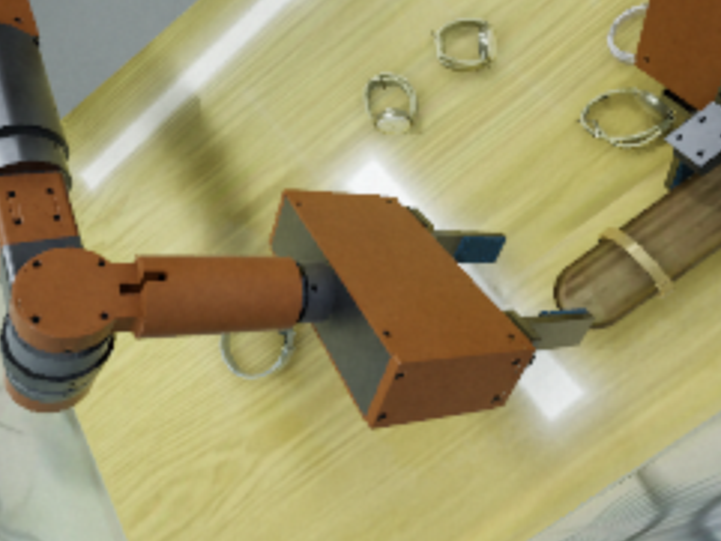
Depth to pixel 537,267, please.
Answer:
approximately 51.2 centimeters
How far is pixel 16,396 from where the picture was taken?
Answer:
approximately 31.2 centimeters
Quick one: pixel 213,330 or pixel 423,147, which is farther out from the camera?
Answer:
pixel 423,147
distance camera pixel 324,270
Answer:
approximately 32.9 centimeters
